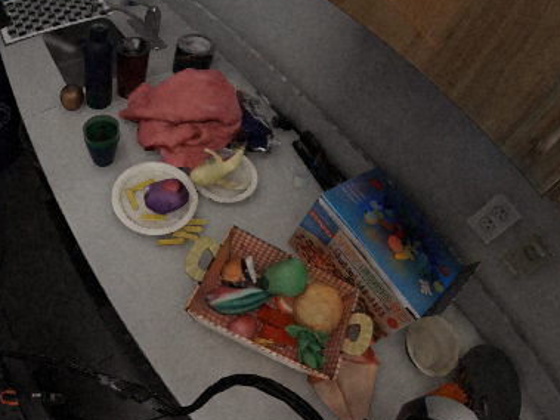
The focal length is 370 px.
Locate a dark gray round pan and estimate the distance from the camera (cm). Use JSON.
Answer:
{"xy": [486, 367], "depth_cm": 74.8}

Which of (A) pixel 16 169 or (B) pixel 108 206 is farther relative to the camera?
(A) pixel 16 169

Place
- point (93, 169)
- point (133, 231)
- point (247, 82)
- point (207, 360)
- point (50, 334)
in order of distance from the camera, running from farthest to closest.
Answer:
point (50, 334) → point (247, 82) → point (93, 169) → point (133, 231) → point (207, 360)

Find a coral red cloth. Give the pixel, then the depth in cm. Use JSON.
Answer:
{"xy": [160, 114], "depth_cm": 76.2}

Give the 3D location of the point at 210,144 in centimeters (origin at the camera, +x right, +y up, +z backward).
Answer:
(-15.9, 15.1, -81.9)

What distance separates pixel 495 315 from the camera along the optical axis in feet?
2.448

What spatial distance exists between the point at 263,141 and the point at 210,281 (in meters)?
0.397

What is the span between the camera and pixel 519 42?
0.242 m

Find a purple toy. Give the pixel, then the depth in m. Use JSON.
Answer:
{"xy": [170, 198], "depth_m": 0.674}

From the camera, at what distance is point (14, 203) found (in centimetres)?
144.9

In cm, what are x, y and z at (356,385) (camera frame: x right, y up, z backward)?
(14.9, -33.5, -63.7)

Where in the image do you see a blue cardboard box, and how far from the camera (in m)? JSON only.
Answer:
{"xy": [386, 229], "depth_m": 0.640}

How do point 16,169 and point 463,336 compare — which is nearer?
point 463,336

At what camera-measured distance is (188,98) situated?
0.800 meters

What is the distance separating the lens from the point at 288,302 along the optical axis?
650mm

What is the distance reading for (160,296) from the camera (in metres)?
0.626

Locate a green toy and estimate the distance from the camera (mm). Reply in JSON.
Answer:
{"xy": [287, 278], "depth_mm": 603}

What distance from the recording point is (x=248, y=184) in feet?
2.670

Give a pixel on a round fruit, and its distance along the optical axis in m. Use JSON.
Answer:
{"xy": [319, 306], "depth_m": 0.592}

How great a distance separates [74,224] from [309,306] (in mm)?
473

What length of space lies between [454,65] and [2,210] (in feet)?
6.128

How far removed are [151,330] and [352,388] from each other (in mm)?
386

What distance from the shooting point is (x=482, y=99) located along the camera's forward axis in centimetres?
29.3
